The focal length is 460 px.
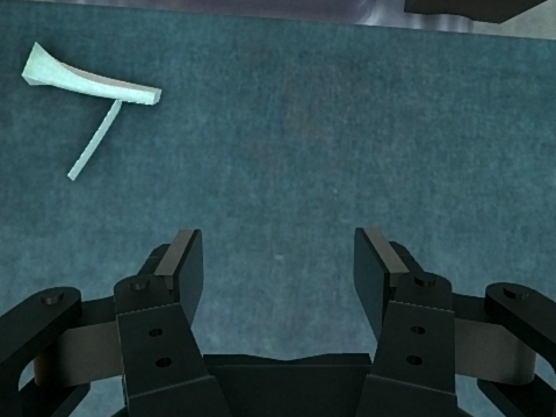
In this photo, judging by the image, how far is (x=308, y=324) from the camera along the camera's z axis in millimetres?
300

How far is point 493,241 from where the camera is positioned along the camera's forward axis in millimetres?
303

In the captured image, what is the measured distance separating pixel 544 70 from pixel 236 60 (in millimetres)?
199

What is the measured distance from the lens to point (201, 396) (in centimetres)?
6.4

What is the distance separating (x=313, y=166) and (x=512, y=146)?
13.0 centimetres

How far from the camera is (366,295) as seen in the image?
141mm

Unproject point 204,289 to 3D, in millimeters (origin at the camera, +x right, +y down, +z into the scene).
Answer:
(-46, 50, 292)

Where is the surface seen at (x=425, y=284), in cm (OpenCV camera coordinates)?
(3.4, 1.7, 10.9)

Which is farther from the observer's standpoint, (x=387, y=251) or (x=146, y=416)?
(x=387, y=251)

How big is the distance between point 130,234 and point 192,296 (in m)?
0.16

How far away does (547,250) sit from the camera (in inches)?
12.09

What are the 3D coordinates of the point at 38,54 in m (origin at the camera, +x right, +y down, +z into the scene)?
(-0.138, -0.090, 0.252)

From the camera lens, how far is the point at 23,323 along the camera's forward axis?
9.4 cm

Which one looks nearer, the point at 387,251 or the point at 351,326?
the point at 387,251

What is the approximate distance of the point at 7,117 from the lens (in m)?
0.27

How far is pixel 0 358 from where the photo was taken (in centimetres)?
8.3

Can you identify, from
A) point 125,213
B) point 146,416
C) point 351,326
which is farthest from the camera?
point 351,326

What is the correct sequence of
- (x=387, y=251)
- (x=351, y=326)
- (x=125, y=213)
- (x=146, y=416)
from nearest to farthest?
(x=146, y=416), (x=387, y=251), (x=125, y=213), (x=351, y=326)

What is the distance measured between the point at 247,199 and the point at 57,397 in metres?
0.19

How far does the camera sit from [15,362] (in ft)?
0.28

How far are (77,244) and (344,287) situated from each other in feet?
0.56

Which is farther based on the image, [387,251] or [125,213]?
[125,213]

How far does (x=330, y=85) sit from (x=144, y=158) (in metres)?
0.12
